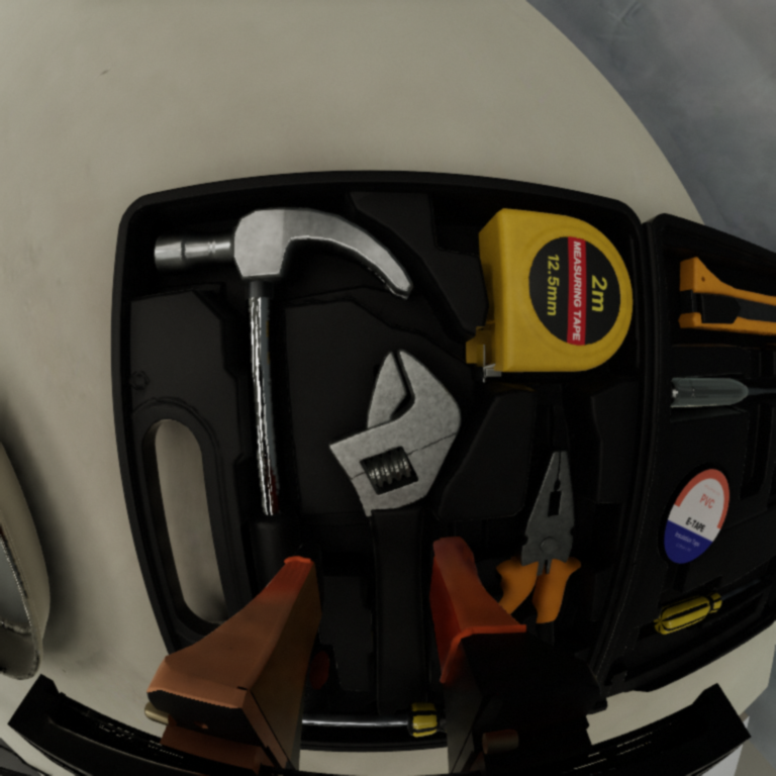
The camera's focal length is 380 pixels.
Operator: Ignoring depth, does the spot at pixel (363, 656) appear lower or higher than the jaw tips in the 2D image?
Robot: lower
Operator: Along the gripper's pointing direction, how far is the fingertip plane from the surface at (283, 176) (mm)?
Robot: 28mm
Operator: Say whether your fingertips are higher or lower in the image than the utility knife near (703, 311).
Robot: lower
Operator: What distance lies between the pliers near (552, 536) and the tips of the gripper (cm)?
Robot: 7.4cm
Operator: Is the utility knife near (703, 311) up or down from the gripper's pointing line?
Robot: up
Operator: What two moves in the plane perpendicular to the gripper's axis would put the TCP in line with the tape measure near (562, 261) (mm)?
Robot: right by 62mm / up by 99mm
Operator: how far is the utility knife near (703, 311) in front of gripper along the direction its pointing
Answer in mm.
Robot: 31mm
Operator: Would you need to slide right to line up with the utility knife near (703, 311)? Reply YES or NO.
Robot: YES
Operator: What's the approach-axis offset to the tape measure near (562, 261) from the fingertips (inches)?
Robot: 0.9in
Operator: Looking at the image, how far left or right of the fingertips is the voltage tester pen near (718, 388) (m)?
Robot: right by 0.159m
